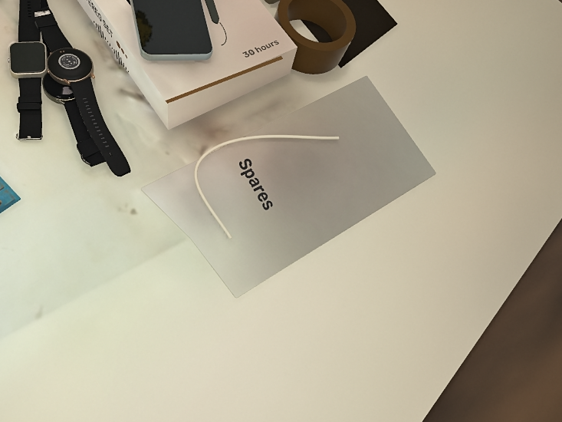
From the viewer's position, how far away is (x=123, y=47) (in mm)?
565

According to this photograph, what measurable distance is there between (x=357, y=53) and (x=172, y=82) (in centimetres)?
27.4

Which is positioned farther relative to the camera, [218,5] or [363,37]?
[363,37]

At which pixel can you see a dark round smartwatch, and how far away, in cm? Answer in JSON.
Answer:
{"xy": [83, 136], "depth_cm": 55.8}

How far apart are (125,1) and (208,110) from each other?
0.147 m

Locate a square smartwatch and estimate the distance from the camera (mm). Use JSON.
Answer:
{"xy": [29, 106], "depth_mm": 550}

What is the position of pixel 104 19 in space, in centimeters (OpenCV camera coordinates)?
(-18.9, -20.5, 56.9)

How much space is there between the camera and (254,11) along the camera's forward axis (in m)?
0.629

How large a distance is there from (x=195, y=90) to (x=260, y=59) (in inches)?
3.54

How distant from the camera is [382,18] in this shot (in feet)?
2.461

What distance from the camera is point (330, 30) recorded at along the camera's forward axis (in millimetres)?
706

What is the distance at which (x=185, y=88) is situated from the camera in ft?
1.826

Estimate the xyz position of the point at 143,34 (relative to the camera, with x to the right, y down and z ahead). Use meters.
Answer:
(-0.142, -0.182, 0.553)

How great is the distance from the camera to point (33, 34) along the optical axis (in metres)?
0.586

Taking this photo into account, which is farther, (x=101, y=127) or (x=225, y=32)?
(x=225, y=32)

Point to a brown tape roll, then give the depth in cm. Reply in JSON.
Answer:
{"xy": [334, 21], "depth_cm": 69.0}

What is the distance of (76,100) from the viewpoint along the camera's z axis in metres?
0.556

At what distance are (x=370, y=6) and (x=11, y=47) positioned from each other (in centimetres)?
46.7

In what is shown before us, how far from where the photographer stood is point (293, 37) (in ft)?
2.075

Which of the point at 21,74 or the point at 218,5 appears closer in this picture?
the point at 21,74
